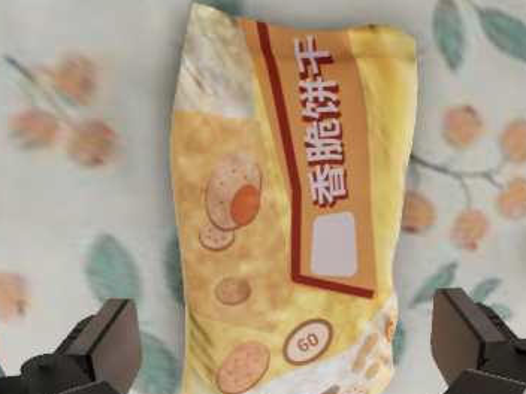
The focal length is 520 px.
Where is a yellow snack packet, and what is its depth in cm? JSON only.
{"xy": [280, 245], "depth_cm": 19.0}
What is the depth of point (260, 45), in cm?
18.3
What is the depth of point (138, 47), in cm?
18.6
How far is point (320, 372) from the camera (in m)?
0.201
